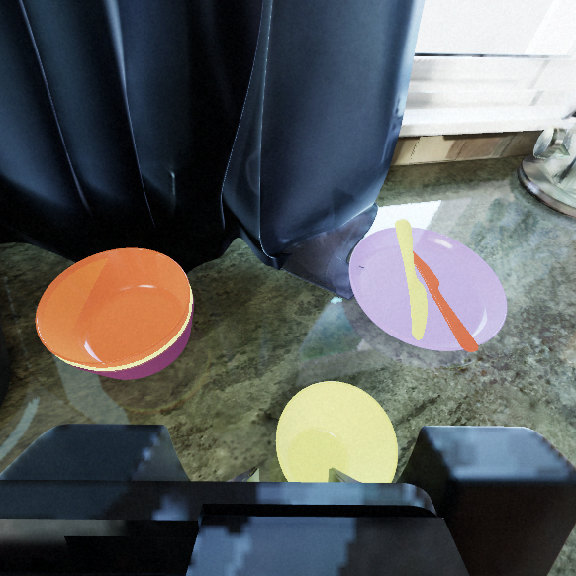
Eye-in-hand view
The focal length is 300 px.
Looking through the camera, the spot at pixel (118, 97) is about 29.2 cm away.
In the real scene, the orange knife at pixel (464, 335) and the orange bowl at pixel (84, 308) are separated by 37.5 cm, point to point.
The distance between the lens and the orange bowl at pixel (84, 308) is 29.4 cm.
